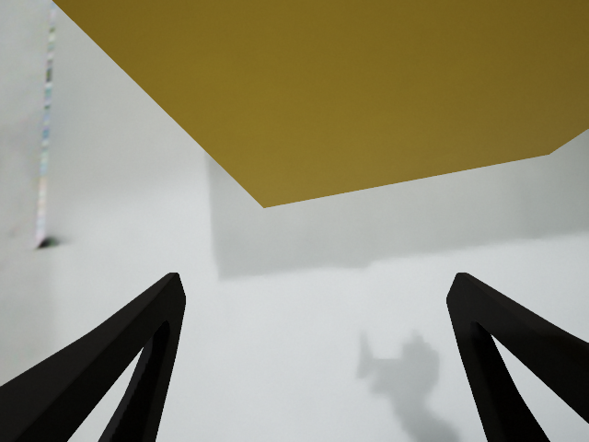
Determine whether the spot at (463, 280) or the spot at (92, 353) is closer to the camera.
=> The spot at (92, 353)
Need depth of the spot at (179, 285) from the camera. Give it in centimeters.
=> 10.3 centimetres
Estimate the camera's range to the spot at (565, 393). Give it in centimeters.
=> 6.3 centimetres
